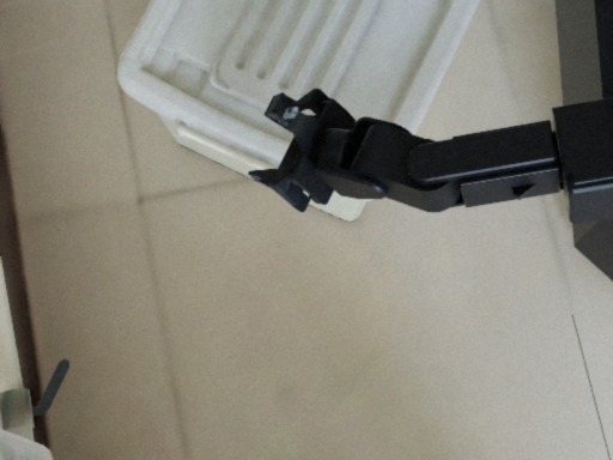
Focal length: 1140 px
the valve lever at (46, 399) observed depth:
1.29 m
the point at (337, 133) observed depth:
1.23 m
the white storage box at (207, 151) observed depth:
1.68 m
the point at (425, 54) observed depth:
1.45 m
the point at (184, 116) observed depth:
1.42 m
